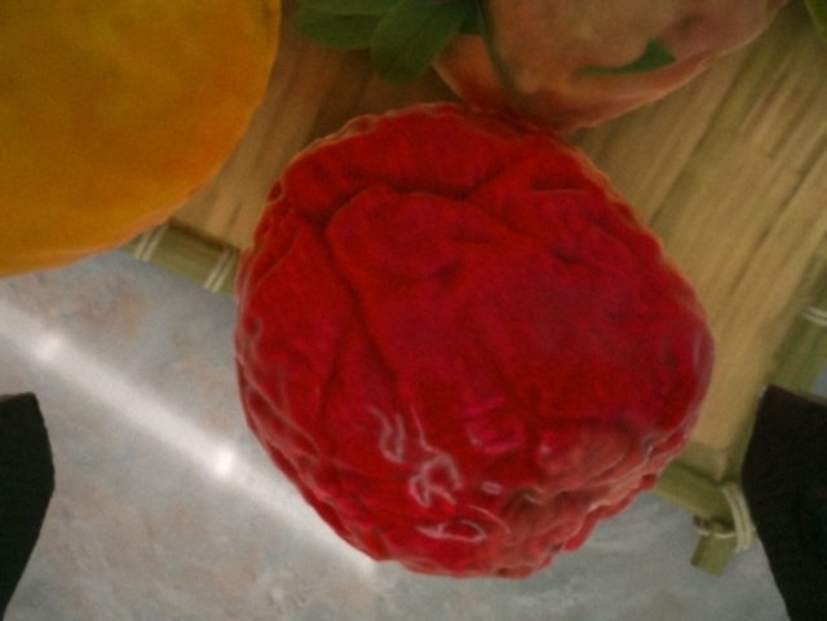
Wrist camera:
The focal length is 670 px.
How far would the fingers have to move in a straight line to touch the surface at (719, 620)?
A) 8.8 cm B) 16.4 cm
B
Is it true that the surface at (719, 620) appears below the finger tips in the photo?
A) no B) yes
B
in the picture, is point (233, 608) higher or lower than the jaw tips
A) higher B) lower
B
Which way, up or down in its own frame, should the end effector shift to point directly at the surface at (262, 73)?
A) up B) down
A
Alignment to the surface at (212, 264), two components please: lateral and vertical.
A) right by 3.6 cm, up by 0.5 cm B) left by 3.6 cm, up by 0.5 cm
B
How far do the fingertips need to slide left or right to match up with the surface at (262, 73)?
left by 1.6 cm
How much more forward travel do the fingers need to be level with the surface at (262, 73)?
1.4 cm
